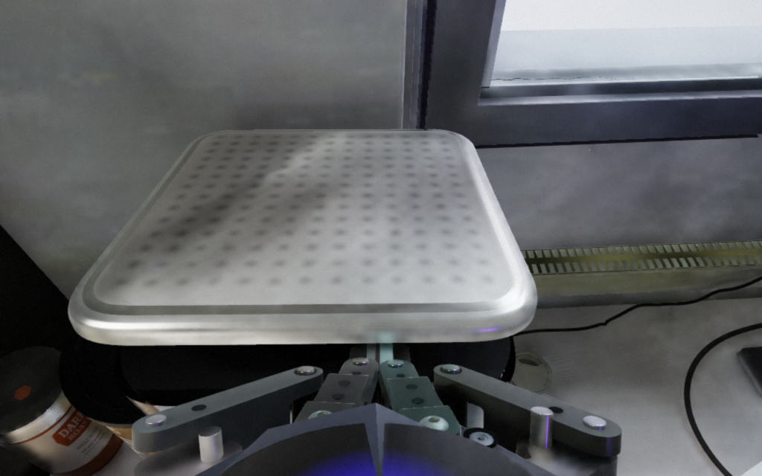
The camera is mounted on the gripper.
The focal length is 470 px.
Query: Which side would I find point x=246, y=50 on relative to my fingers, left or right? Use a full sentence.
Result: Aligning the TCP with point x=246, y=50 requires a shift to the left.
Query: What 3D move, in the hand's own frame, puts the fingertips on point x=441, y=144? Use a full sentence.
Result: Using the gripper's own axes, the move from the fingertips to point x=441, y=144 is 42 millimetres right, 104 millimetres up and 125 millimetres forward.
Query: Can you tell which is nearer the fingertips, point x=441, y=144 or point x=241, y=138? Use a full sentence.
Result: The fingertips lie closer to one of point x=441, y=144 and point x=241, y=138: point x=441, y=144.
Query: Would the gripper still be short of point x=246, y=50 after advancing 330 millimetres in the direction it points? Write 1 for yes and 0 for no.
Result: 0
